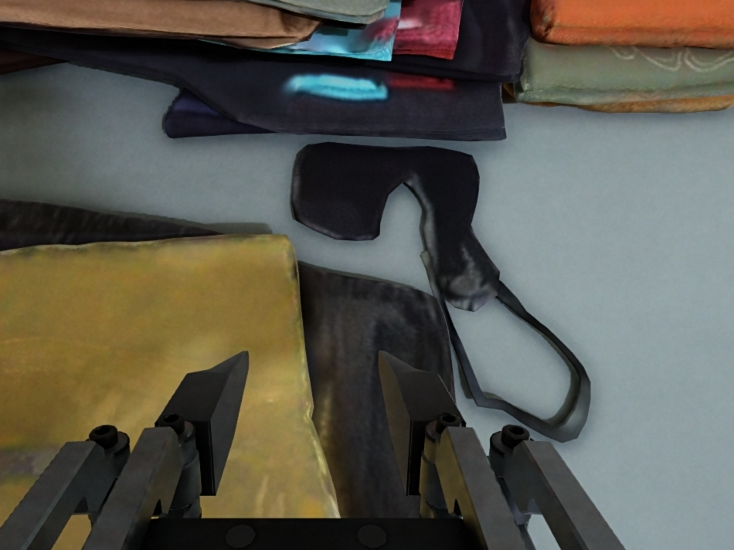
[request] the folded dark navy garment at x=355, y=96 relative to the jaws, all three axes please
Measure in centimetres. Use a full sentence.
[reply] You'd move 2.3 cm to the right, 10.1 cm up and 11.9 cm forward.
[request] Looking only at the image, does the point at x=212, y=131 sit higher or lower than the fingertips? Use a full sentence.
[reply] The point at x=212, y=131 is higher in the image.
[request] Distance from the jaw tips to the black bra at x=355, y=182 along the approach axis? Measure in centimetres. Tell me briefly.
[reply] Around 11.1 cm to go.
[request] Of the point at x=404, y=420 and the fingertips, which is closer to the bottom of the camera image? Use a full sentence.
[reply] The point at x=404, y=420 is nearer the bottom of the camera image than the fingertips.
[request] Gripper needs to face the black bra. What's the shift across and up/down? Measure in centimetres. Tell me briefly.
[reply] Go 2.3 cm to the right and 5.5 cm up.
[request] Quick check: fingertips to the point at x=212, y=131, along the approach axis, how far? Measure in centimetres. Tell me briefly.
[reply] I'd say 12.8 cm.
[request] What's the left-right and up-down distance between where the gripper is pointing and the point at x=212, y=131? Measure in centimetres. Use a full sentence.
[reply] The move is 6.0 cm to the left and 8.3 cm up.
